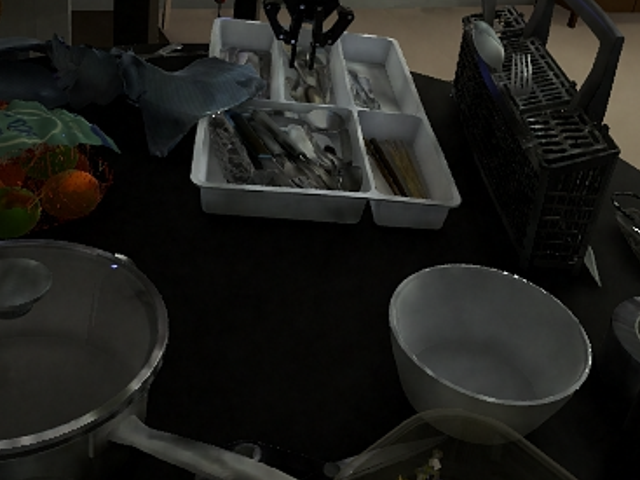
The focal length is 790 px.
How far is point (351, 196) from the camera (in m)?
0.82
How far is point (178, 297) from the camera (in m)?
0.71
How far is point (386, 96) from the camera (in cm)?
117.7
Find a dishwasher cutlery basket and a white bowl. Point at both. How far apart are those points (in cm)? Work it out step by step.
Dishwasher cutlery basket: pixel (510, 150), depth ≈ 89.5 cm
White bowl: pixel (511, 376), depth ≈ 68.5 cm
Offset across the image ≈ 19.9 cm
Depth offset = 89.5 - 68.5 = 21.0 cm
Distance = √(offset across the image² + depth offset²) = √(19.9² + 21.0²) = 28.9 cm
